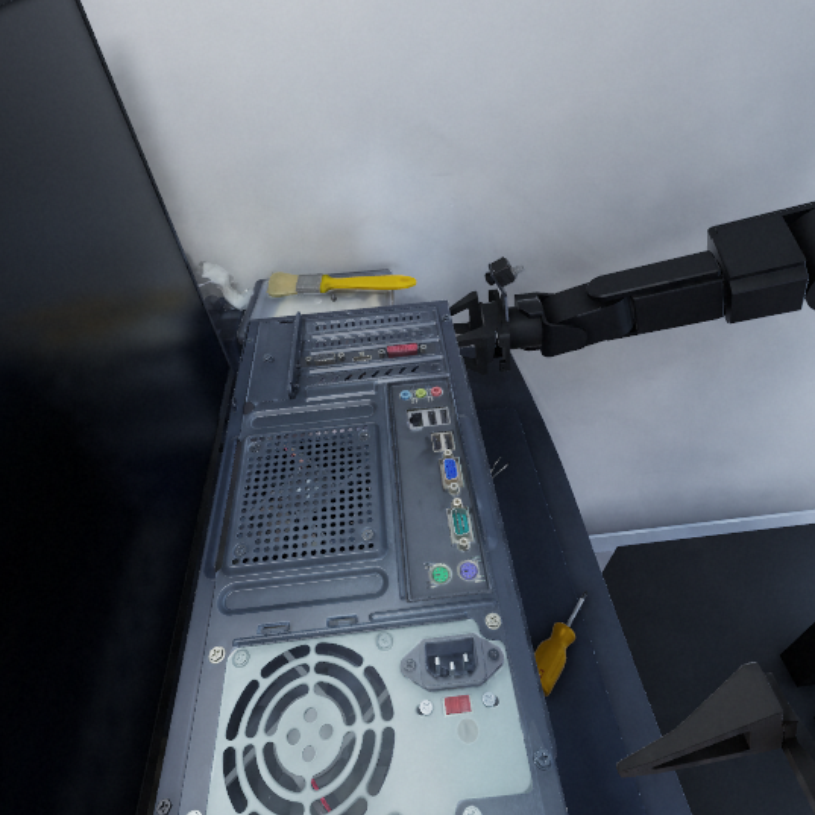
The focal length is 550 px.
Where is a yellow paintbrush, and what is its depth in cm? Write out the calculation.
Location: (278, 286)
Edges: (268, 284), (415, 284)
Size in the image = 415 − 268 = 147 px
Real size ≈ 19.2 cm
Depth = focal length × real size / size in the image = 550 × 19.2 / 147 = 71.8 cm
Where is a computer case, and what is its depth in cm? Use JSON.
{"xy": [425, 720], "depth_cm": 25.1}
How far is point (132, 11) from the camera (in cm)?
54.3
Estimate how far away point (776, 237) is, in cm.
63.5
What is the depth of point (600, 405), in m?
1.01
